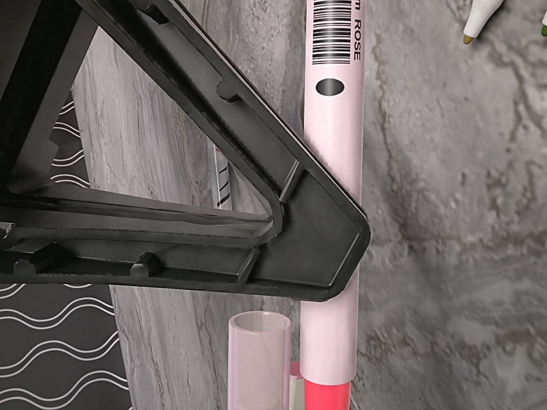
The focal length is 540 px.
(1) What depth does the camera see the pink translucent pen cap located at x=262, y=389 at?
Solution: 86 millimetres
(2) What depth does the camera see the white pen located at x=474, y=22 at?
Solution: 150 millimetres
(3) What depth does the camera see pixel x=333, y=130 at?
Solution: 83 millimetres
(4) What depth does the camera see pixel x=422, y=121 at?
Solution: 179 millimetres
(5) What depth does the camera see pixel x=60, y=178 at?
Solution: 663 millimetres
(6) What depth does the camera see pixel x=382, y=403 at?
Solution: 203 millimetres
